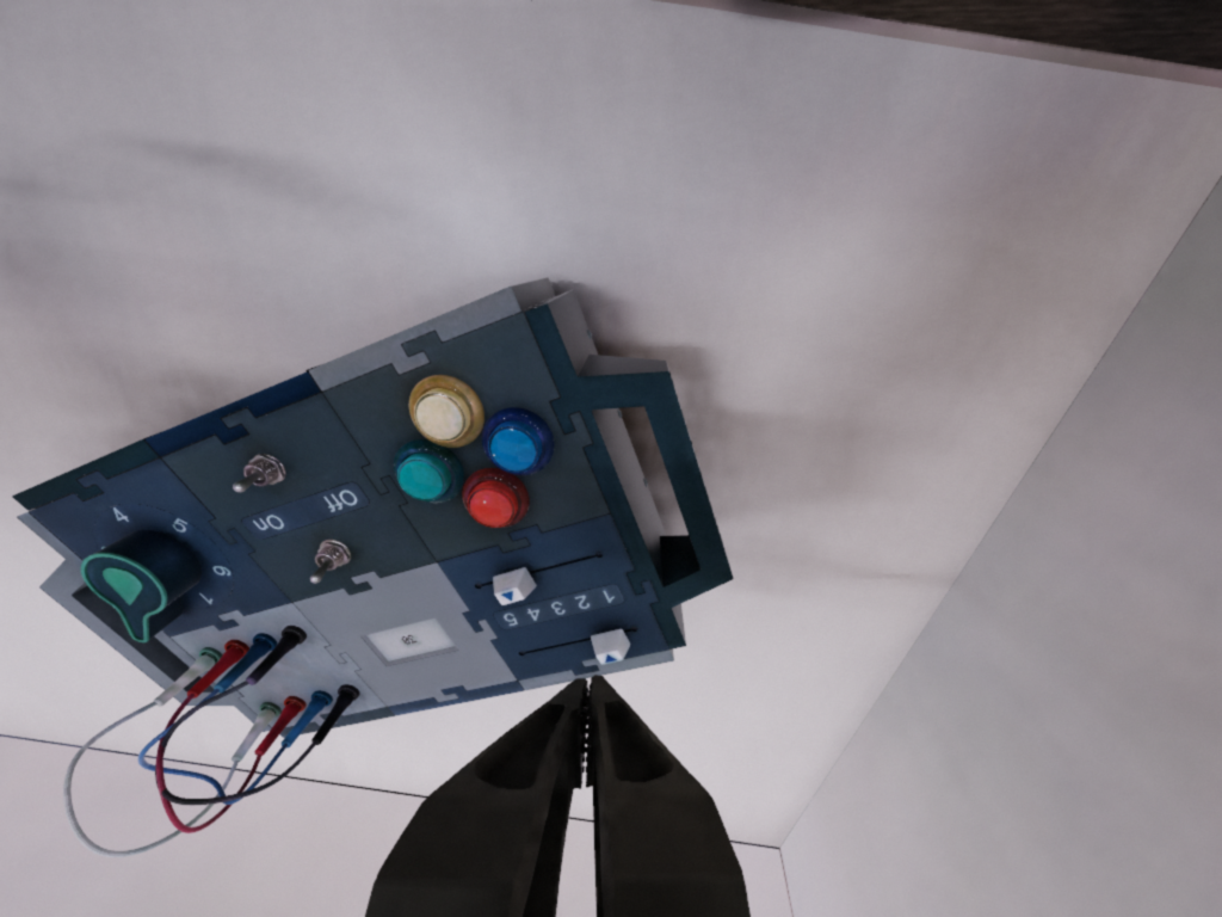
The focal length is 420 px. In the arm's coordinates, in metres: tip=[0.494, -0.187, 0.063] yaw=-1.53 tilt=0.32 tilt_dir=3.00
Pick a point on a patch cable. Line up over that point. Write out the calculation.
Patch cable: at (74, 761)
Going straight down, the gripper lands at: (605, 539)
Gap right in the picture ≈ -0.267 m
Gap up in the picture ≈ -0.100 m
Picture right, in the arm's axes = (cos(yaw), sin(yaw)) = (cos(-1.53), sin(-1.53)) = (0.041, -0.999)
Picture up, in the arm's axes = (-sin(yaw), cos(yaw)) = (0.999, 0.041)
Move = gap right × picture right + gap up × picture up = -0.267 × (0.041, -0.999) + (-0.100) × (0.999, 0.041) = (-0.111, 0.263) m
Target = tip + move = (0.494, -0.187) + (-0.111, 0.263) = (0.383, 0.076) m
Length of the move = √((-0.111)² + 0.263²) = 0.285 m
Already lined up (within 0.02 m)? 0.285 ≥ 0.02, so no
